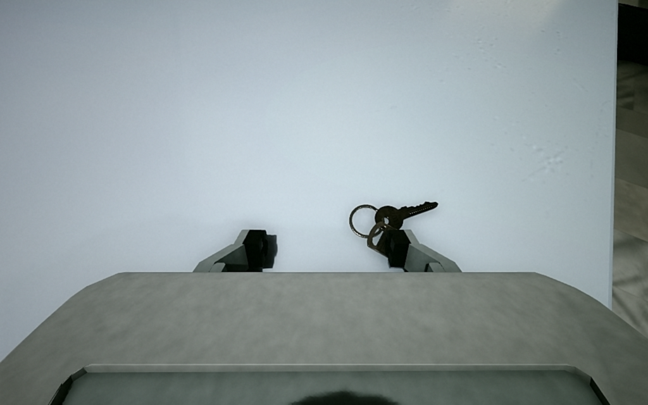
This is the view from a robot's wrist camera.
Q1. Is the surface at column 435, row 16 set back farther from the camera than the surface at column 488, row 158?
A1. yes

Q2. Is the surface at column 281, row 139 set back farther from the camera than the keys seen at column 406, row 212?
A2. yes

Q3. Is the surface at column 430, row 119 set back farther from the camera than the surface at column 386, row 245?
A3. yes

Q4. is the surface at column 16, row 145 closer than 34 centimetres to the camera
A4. yes

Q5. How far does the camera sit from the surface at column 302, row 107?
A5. 21.0 centimetres

